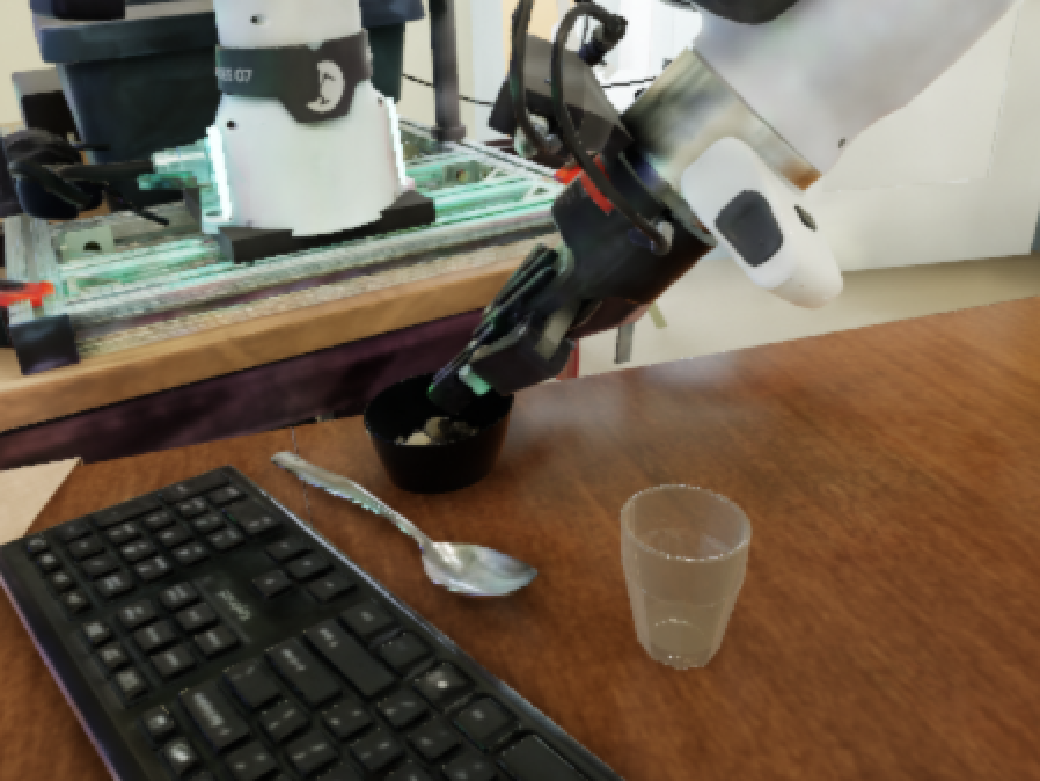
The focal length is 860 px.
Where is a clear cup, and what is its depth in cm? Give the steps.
Location: (663, 529)
Edge pixels: (685, 486), (685, 666)
Size in pixels = 666 - 486 = 180 px
Real size ≈ 7.4 cm
Distance = focal length × real size / size in pixels = 860 × 7.4 / 180 = 35.4 cm
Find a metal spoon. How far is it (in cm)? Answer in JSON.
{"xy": [457, 573], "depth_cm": 42.4}
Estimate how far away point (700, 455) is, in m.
0.51
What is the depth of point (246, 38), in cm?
62.6
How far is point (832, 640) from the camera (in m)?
0.37
